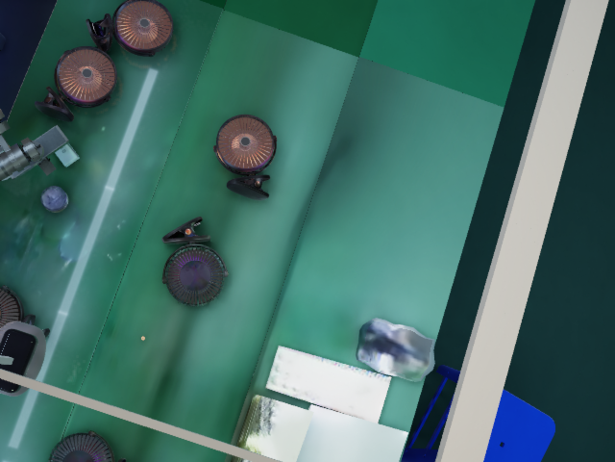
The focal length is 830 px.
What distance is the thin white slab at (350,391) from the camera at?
2.08m
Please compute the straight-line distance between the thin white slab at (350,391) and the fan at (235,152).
0.67m
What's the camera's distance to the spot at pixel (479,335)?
1.24m
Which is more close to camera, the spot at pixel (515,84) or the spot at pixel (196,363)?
the spot at pixel (196,363)
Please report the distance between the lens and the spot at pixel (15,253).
2.06m
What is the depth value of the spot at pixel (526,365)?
2.89m
